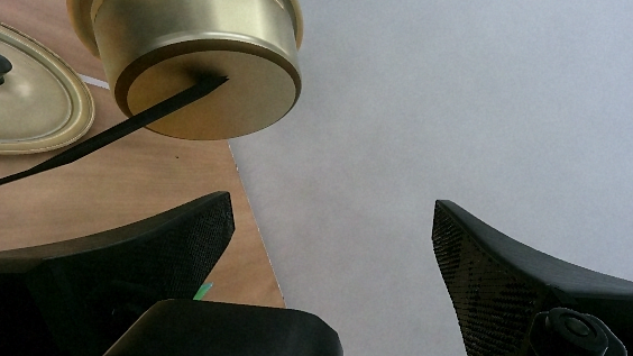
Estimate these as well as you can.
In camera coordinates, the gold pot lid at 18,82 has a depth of 31.4 centimetres.
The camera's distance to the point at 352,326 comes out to 39.9 centimetres.
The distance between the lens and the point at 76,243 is 7.6 centimetres.
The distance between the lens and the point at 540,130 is 26.9 centimetres.
